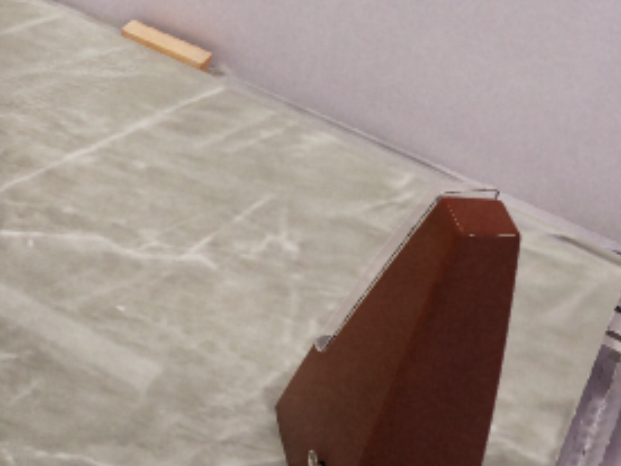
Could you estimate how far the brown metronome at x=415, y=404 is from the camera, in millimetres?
approx. 674 millimetres
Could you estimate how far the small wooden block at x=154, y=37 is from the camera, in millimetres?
approx. 1073 millimetres
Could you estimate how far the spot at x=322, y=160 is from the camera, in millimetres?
approx. 1006 millimetres
